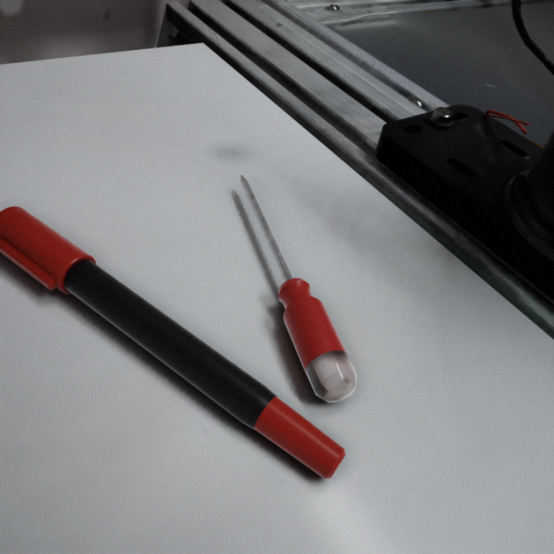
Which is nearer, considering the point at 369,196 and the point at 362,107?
the point at 369,196

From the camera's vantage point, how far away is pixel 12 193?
19.8cm

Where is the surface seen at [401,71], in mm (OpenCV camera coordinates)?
(86, -142, 346)

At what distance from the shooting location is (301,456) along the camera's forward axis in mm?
132

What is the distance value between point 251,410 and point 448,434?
0.061 meters

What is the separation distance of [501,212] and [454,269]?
0.032 metres

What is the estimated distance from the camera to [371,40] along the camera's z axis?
14.92 inches

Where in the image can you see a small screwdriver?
[300, 317]

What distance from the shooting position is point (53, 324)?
0.158 metres

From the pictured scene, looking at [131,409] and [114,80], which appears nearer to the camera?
[131,409]

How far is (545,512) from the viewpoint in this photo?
0.454ft

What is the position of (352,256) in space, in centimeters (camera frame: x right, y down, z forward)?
(3.0, -0.8, 20.1)

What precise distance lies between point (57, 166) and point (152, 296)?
0.085 metres

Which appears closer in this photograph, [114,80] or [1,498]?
[1,498]

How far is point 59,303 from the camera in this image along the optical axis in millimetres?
164

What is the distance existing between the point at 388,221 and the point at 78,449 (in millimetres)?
151

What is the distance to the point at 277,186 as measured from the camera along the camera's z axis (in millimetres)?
227

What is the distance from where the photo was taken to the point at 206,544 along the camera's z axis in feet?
0.396
